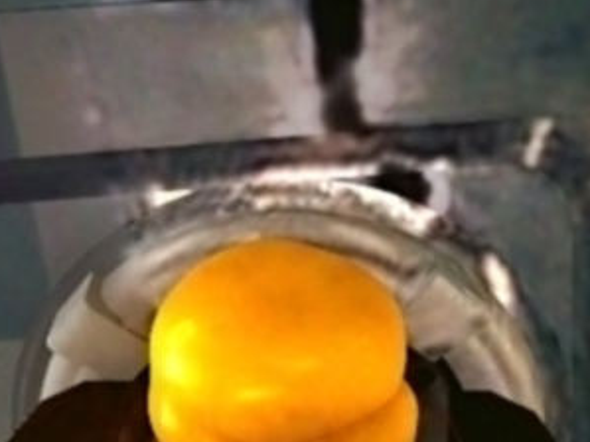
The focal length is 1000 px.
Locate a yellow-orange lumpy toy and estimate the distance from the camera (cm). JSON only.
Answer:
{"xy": [279, 377], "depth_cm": 12.4}

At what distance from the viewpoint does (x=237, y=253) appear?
0.140m

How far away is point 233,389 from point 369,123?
0.044 metres

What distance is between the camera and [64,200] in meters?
0.152

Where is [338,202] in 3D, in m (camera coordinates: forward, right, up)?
(0.150, 0.007, 0.003)

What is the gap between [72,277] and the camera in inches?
6.16

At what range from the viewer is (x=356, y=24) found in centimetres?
13.8

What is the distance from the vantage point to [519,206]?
15.1 cm

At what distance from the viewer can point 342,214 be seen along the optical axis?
15.0 centimetres

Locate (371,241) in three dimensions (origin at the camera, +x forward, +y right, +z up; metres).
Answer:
(0.147, 0.011, -0.003)

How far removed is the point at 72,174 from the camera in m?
0.148

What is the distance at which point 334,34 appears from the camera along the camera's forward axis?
5.44 inches
